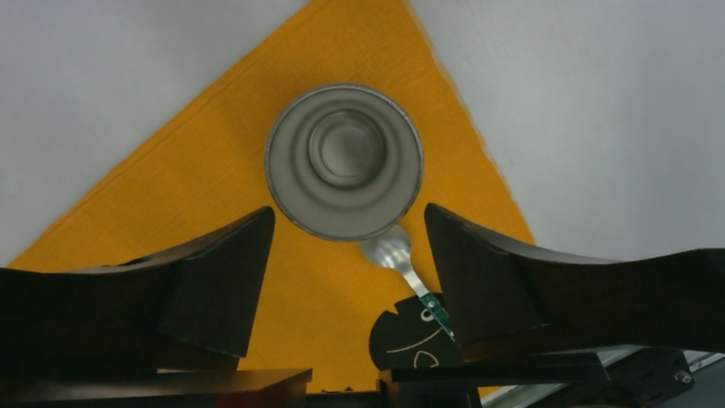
### Depth estimate for the spoon @ [385, 255], please. Measure in mm.
229 millimeters.

### Depth estimate for the spot at [42, 26], please. Measure in mm.
168 millimeters.

### Depth estimate for the spot at [113, 181], please. Measure in mm.
199 millimeters.

### Depth estimate for the spot at [214, 283], please. Measure in mm.
85 millimeters.

### Depth estimate for the spot at [355, 316], please. Measure in mm.
250 millimeters.

### Depth estimate for the spot at [88, 405], please. Measure in mm.
24 millimeters.

### Guess how far the spot at [663, 74] is from the lens. Measure in mm.
200 millimeters.

### Guess how far the spot at [461, 246] is from the lens. Measure in mm.
104 millimeters.

